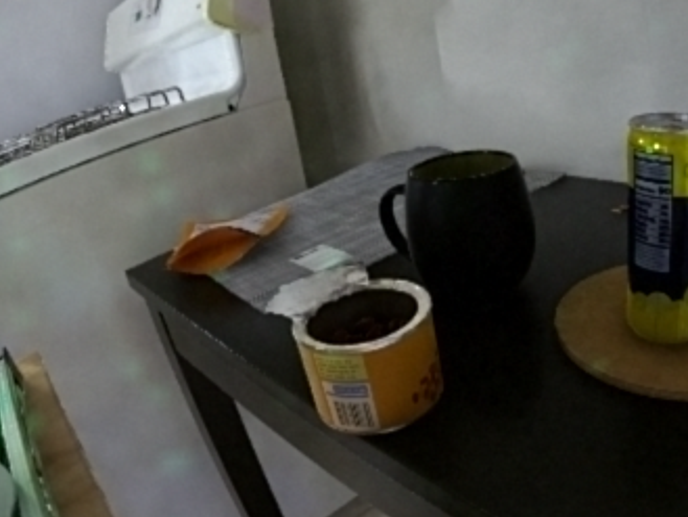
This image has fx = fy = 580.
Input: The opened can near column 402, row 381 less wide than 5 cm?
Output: no
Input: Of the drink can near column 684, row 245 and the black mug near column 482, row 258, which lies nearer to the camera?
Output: drink can
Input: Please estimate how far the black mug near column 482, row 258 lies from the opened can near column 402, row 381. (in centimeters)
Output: 13.0
